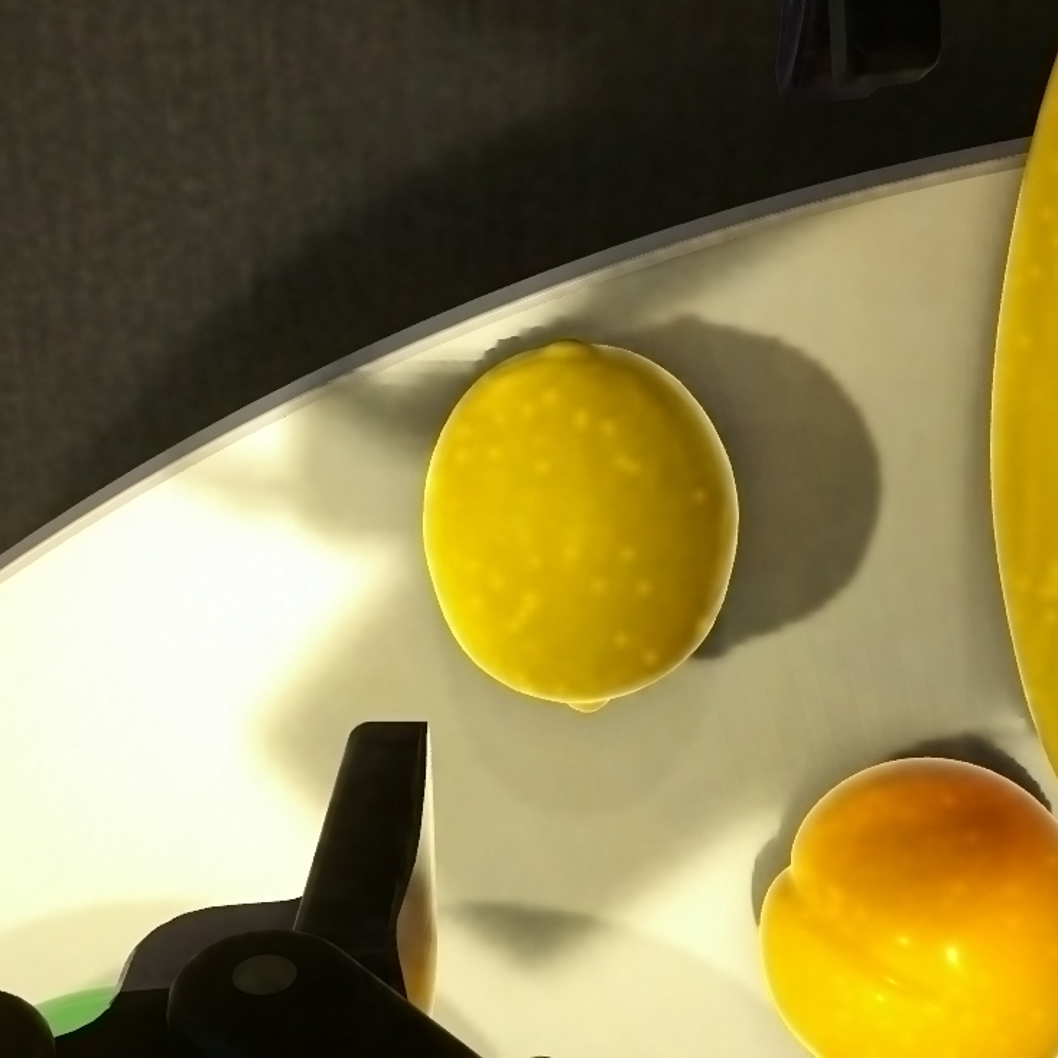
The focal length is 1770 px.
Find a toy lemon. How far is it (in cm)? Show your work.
Position in the image: (549, 510)
Edge pixels: (526, 694), (632, 352)
Size in pixels = √((632 - 526)² + (694 - 352)²) = 358 px
Real size ≈ 5.8 cm
Depth = focal length × real size / size in pixels = 1770 × 5.8 / 358 = 28.7 cm
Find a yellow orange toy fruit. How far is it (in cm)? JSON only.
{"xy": [912, 912], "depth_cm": 29.8}
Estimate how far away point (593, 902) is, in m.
0.354
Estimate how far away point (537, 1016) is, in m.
0.363
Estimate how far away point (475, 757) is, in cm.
34.4
